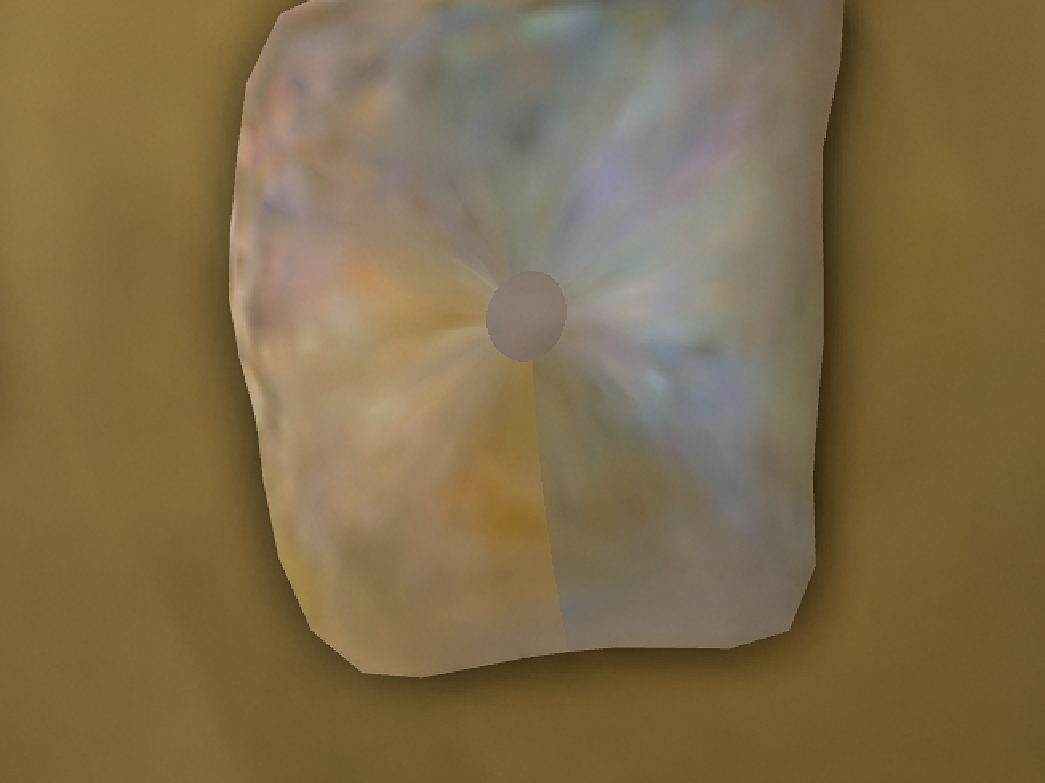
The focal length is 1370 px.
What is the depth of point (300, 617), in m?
0.12
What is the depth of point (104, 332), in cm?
11.4
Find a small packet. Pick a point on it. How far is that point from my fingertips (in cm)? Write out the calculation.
Where the fingertips would meet: at (538, 224), depth ≈ 10.2 cm
Small packet: at (453, 413), depth ≈ 10.3 cm
Ahead = object depth - fingertip depth = 10.3 - 10.2 = 0.1 cm
Right of the fingertips ≈ -0.6 cm
Down from the fingertips ≈ 1.4 cm
Total distance = √(ahead² + right² + down²) = √(0.1² + (-0.6)² + 1.4²) = 1.5 cm
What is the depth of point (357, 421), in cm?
10.3
